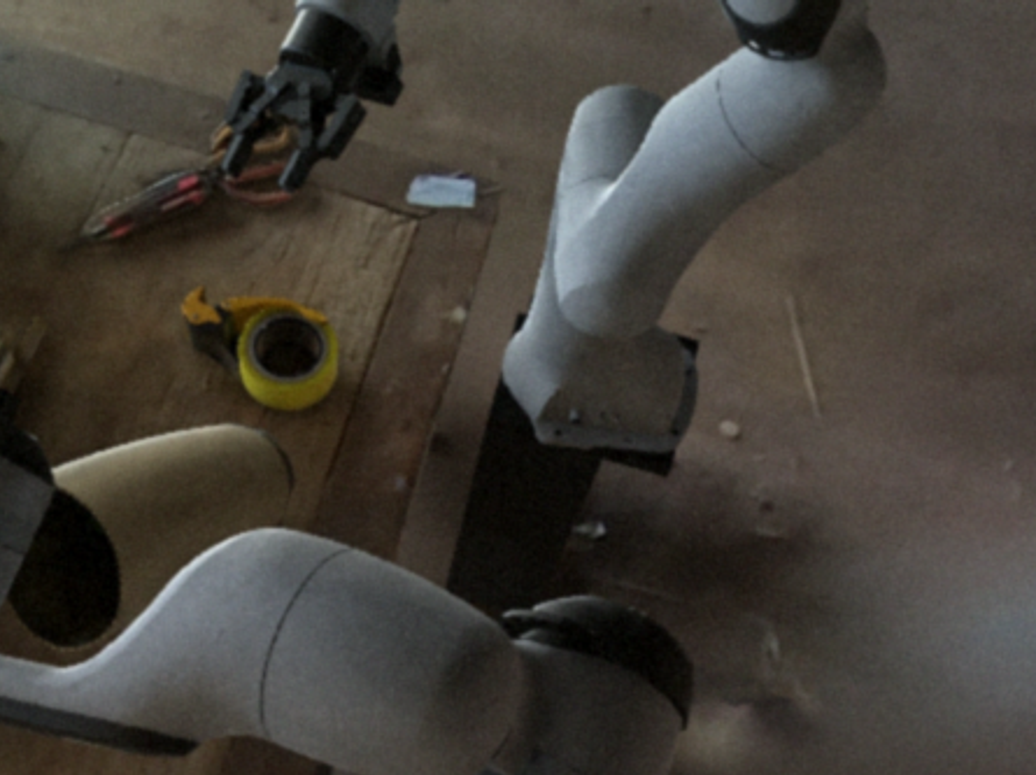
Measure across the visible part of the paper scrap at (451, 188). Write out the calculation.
True span ≈ 8.5 cm
Edges: (407, 188), (477, 188)
Span in the image = 477 - 407 = 70 px
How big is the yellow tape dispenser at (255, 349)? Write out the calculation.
True span ≈ 16.7 cm
Edges: (191, 340), (337, 362)
Span in the image = √((337 - 191)² + (362 - 340)²) = 148 px
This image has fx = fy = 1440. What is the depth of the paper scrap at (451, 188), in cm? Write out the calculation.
Depth = focal length × true span / span in the image = 1440 × 8.5 / 70 = 174.9 cm
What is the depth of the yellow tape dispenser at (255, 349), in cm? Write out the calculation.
Depth = focal length × true span / span in the image = 1440 × 16.7 / 148 = 162.5 cm
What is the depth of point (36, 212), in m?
1.69
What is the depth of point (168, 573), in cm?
119.1
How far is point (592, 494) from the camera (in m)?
2.31
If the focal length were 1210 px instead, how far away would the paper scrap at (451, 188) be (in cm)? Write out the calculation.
Depth = focal length × true span / span in the image = 1210 × 8.5 / 70 = 146.9 cm
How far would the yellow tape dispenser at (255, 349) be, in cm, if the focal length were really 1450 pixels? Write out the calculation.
Depth = focal length × true span / span in the image = 1450 × 16.7 / 148 = 163.6 cm
